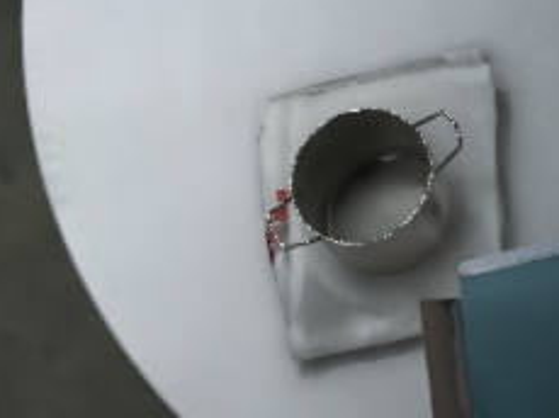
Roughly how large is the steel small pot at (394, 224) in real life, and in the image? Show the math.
Physical size ≈ 10.3 cm
Opposite edges: (353, 272), (374, 109)
Size in the image = √((374 − 353)² + (272 − 109)²) = 164 px
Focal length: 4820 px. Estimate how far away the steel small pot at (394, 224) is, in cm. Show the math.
Distance = focal length × physical size / size in the image = 4820 × 10.3 / 164 = 302.7 cm
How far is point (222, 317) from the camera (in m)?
3.09
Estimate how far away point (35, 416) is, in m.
3.95
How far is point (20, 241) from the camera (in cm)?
402.0
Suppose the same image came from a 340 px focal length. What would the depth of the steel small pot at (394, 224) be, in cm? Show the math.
Distance = focal length × physical size / size in the image = 340 × 10.3 / 164 = 21.4 cm
